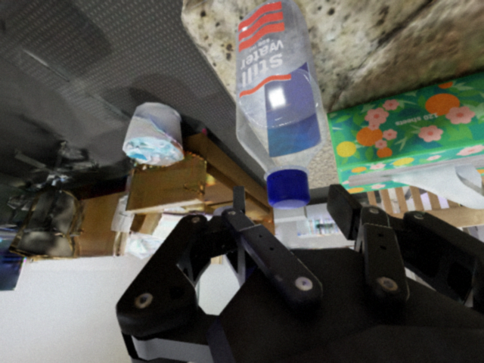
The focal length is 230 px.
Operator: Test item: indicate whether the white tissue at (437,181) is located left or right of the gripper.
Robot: Easy: right.
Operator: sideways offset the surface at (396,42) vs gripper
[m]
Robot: My estimate is 0.128 meters right.
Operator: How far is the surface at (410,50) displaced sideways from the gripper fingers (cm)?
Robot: Around 14.9 centimeters right.
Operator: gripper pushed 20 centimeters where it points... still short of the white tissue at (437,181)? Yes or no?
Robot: no
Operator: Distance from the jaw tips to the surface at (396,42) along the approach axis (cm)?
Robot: Roughly 11.4 centimeters.
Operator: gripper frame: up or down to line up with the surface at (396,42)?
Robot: You'd move up.
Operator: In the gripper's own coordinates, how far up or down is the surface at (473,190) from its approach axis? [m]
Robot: The gripper should go 0.039 meters down.
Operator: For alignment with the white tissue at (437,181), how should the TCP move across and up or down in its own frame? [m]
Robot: It's 0.225 meters right and 0.035 meters down.
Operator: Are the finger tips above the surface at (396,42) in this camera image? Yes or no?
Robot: No.
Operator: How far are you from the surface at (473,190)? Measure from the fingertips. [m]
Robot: It's 0.269 meters.
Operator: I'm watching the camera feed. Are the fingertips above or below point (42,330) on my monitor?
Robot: The fingertips appear above point (42,330) in the camera image.
